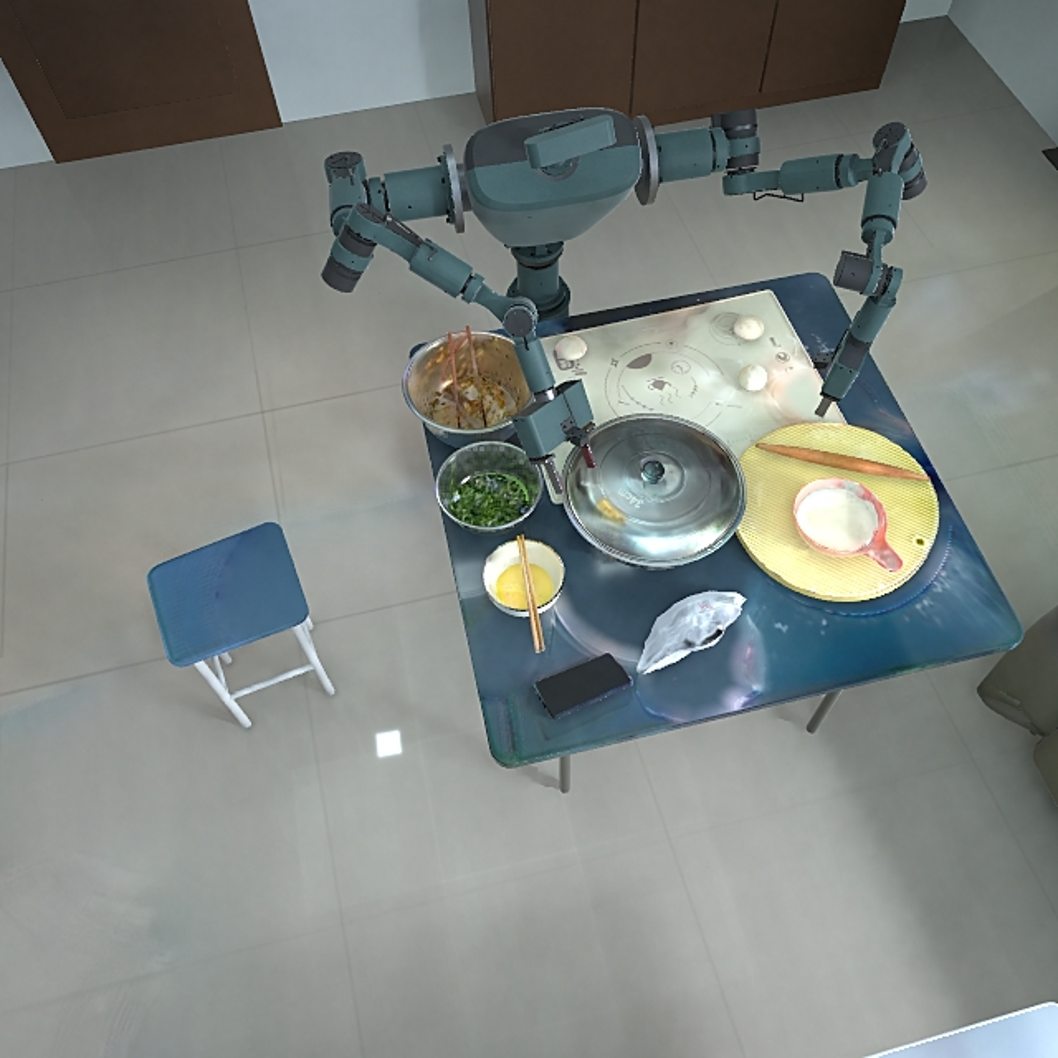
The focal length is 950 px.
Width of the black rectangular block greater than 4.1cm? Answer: Yes.
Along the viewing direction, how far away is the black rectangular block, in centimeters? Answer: Around 165cm.
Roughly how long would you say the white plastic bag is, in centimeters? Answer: Around 20cm.
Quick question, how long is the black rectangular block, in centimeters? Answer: Around 16cm.
